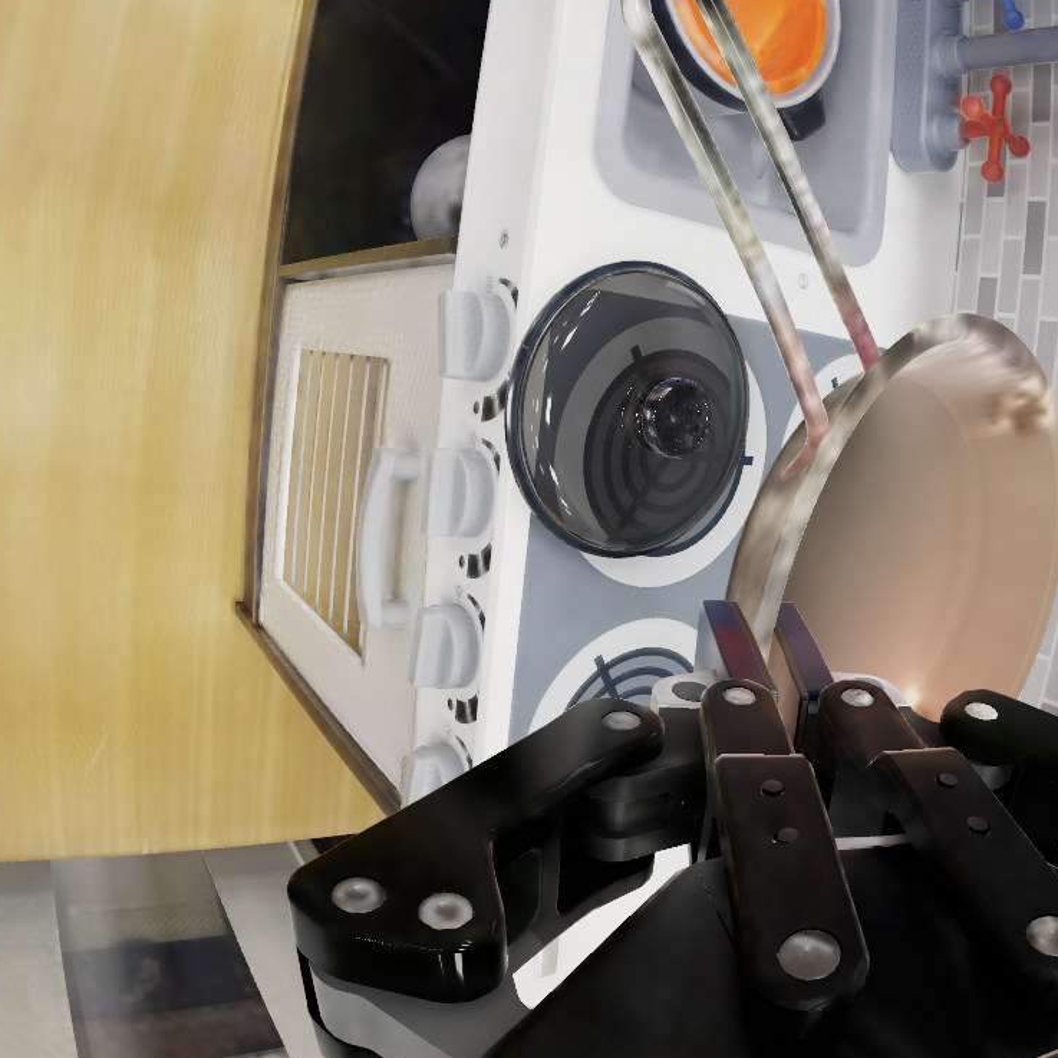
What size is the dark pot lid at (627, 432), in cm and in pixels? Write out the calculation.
Actual size ≈ 12.0 cm
Edges: (627, 260), (627, 558)
Size in the image = 558 - 260 = 298 px
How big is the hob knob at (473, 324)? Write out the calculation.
Actual size ≈ 3.9 cm
Edges: (473, 291), (473, 381)
Size in the image = 381 - 291 = 90 px
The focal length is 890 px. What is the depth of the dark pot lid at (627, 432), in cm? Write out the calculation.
Depth = focal length · actual size / size in the image = 890 · 12.0 / 298 = 35.8 cm
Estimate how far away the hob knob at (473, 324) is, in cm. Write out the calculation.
Depth = focal length · actual size / size in the image = 890 · 3.9 / 90 = 38.6 cm
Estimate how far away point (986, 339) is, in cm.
18.1
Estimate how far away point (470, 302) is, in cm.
37.7
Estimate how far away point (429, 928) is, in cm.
8.0
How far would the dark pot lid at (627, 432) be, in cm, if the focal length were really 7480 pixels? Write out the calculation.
Depth = focal length · actual size / size in the image = 7480 · 12.0 / 298 = 301.2 cm
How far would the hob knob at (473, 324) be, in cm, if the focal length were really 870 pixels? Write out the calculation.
Depth = focal length · actual size / size in the image = 870 · 3.9 / 90 = 37.7 cm
